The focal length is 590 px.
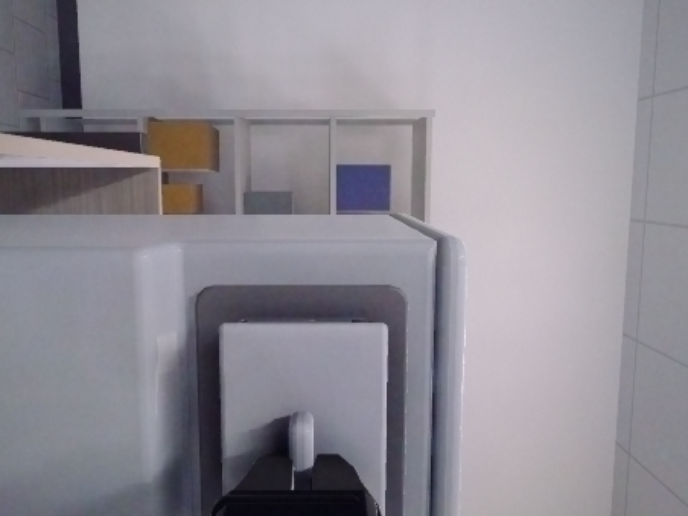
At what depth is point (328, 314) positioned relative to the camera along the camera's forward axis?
0.621 feet

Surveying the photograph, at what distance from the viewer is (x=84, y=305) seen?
17.1 centimetres

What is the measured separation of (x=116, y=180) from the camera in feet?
1.749

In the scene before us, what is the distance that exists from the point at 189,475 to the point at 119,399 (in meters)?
0.041

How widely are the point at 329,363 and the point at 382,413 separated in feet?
0.072

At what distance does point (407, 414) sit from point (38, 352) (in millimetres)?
118

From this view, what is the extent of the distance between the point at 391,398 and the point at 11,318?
0.120m

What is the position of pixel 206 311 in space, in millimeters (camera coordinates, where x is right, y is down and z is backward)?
(-44, 17, -187)

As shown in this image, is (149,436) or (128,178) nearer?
(149,436)

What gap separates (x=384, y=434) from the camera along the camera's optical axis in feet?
0.575

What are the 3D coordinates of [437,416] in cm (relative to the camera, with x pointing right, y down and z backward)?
(3.1, 5.3, -19.7)

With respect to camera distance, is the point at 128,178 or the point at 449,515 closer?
the point at 449,515

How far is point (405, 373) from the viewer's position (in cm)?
19.3

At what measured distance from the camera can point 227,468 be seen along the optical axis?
6.87 inches

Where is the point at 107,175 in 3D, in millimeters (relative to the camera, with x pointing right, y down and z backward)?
(-218, -76, -532)

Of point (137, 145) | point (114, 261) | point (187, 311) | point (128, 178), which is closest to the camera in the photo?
point (114, 261)

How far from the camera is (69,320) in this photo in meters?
0.171

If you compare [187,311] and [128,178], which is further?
[128,178]

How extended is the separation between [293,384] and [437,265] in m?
0.060

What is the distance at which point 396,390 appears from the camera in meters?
0.194

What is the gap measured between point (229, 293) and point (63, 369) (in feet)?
0.177

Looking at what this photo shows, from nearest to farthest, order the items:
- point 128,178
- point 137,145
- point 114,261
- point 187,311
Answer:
point 114,261 → point 187,311 → point 137,145 → point 128,178

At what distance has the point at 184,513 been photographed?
198 millimetres
